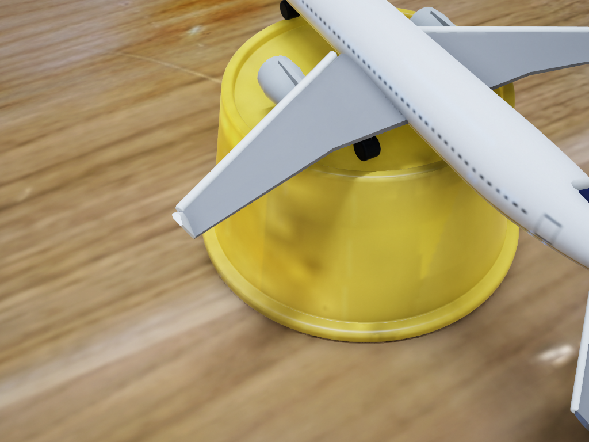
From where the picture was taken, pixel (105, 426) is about 5.8 inches away.
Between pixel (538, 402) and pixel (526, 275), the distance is 1.4 inches.
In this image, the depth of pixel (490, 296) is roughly 6.6 inches.
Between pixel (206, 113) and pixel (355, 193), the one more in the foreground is pixel (355, 193).
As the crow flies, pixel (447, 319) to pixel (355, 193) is 1.8 inches.
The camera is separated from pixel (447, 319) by 6.3 inches.
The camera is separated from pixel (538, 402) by 5.8 inches.
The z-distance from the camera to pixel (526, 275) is 6.8 inches.
